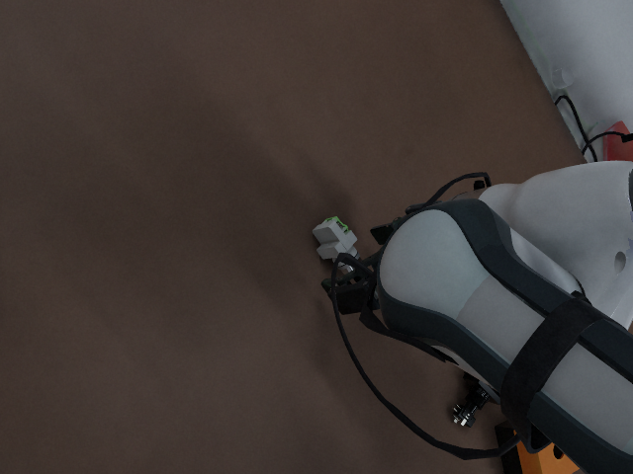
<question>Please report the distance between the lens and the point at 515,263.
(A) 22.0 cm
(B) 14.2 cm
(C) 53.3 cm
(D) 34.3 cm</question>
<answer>(D)</answer>
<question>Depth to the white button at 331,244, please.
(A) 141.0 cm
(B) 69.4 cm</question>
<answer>(B)</answer>
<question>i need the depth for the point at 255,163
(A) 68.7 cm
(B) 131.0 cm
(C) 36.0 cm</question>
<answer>(A)</answer>
